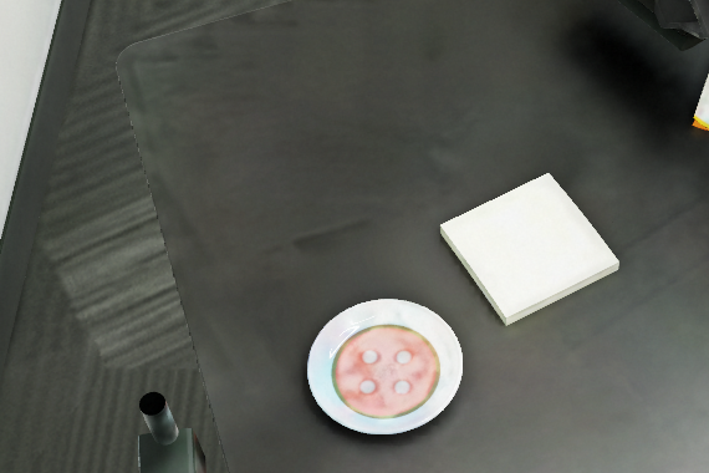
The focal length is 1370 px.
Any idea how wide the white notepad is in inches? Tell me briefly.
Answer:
Measured across, the white notepad comes to 3.1 in.
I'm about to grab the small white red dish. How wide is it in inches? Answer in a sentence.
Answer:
A grasp on the small white red dish requires a jaw opening of about 3.5 in.
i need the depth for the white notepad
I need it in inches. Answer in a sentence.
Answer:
The white notepad appears at a camera distance of 32.2 in.
